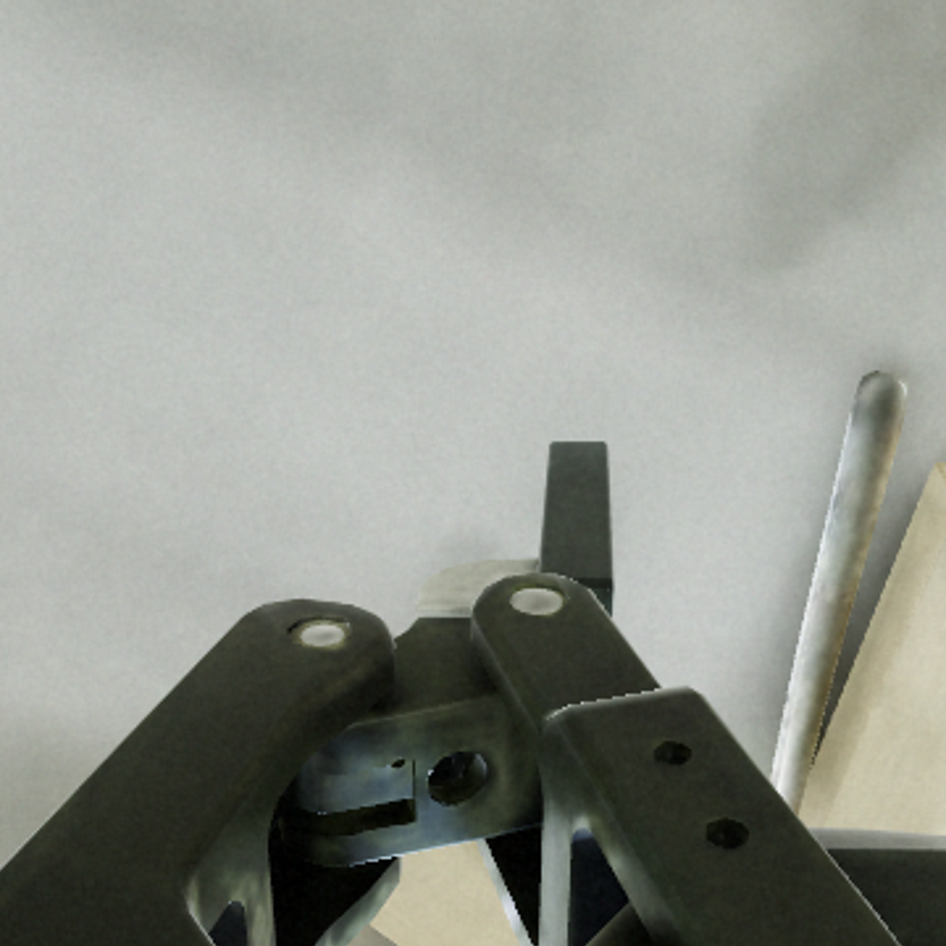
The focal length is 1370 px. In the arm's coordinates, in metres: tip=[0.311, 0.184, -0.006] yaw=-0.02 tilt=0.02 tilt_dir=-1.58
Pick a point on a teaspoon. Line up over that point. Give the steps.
Teaspoon: pixel (863, 455)
Spot straight below the gripper: (761, 396)
Error right in the image ≈ 0.015 m
Error up in the image ≈ -0.008 m
Image right, in the arm's axes = (cos(yaw), sin(yaw)) = (cos(-0.02), sin(-0.02)) = (1.000, -0.020)
Image up, in the arm's axes = (-sin(yaw), cos(yaw)) = (0.020, 1.000)
Move = error right × image right + error up × image up = 0.015 × (1.000, -0.020) + (-0.008) × (0.020, 1.000) = (0.015, -0.008) m
Goal = tip + move = (0.311, 0.184) + (0.015, -0.008) = (0.326, 0.176) m
Distance to move = √(0.015² + (-0.008)²) = 0.017 m
Lined up already (within 0.02 m)? 0.017 < 0.02, so yes
